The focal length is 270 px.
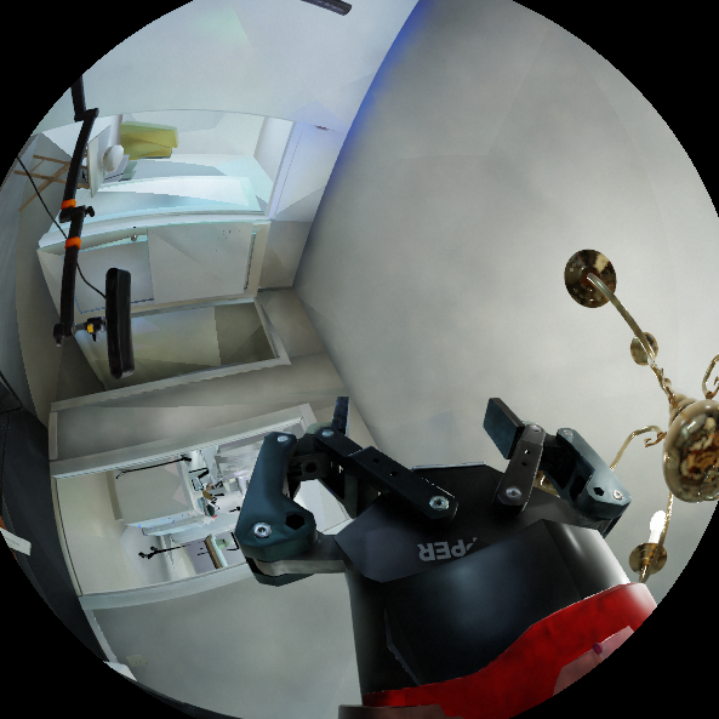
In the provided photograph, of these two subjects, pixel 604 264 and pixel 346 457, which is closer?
pixel 346 457

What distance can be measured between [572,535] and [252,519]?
8.1cm

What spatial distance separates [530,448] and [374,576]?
3.08 inches

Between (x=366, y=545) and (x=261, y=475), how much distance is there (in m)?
0.043

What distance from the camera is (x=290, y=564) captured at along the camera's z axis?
61mm

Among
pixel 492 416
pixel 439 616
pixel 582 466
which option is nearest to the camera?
pixel 439 616

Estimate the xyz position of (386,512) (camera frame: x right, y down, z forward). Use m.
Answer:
(0.009, 0.047, 0.075)

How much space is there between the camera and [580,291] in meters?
0.283

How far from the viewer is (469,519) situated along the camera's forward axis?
6.7 centimetres

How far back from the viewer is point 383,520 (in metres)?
0.071

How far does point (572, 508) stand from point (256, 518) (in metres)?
0.111

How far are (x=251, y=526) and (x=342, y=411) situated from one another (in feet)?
0.261

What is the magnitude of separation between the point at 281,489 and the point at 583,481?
129 millimetres

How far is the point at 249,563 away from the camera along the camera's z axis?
0.198 ft

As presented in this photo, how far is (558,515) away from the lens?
0.062 m

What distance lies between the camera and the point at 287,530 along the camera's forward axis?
6.2 centimetres

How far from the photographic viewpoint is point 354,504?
95 mm

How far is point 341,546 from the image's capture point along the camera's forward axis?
0.062 metres

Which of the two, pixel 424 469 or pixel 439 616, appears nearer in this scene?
pixel 439 616

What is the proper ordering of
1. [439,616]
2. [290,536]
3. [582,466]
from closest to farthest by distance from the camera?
[439,616], [290,536], [582,466]

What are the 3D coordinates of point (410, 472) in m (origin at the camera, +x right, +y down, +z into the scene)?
(0.017, 0.037, 0.082)

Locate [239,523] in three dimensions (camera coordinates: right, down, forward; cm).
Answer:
(-3.4, 4.7, 6.2)
